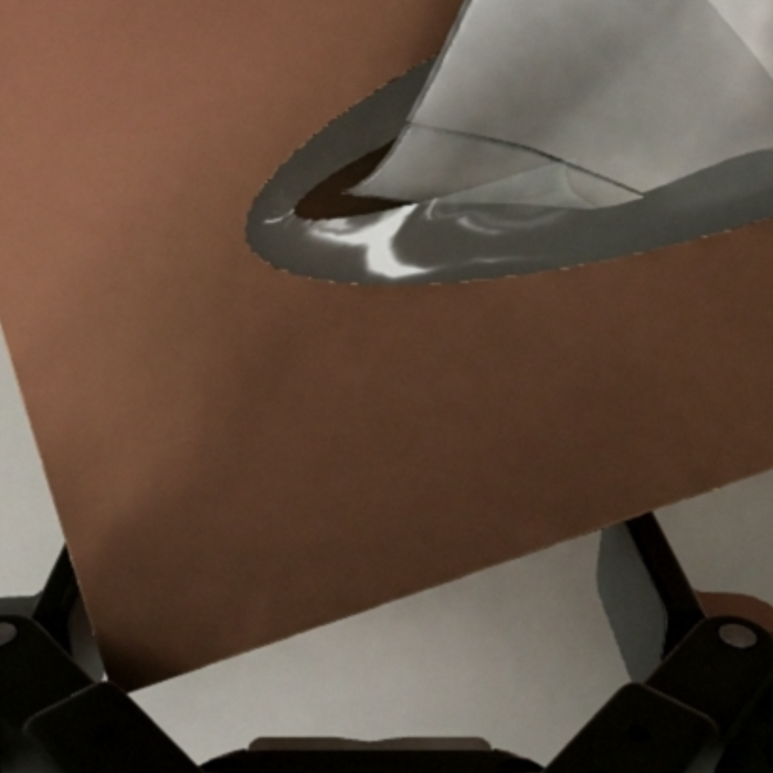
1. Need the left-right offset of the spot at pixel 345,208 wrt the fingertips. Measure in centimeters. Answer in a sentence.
It's 0.3 cm left.
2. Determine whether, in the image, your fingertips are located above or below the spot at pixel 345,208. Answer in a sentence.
The fingertips appear below the spot at pixel 345,208 in the image.
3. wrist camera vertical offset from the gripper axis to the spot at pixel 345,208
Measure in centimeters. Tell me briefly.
Around 5.7 cm up, I think.
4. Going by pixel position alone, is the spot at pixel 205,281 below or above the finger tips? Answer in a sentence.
In the frame, the spot at pixel 205,281 is above the finger tips.
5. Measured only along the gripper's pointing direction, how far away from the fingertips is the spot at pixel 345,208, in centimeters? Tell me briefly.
Looks like 0.6 cm.
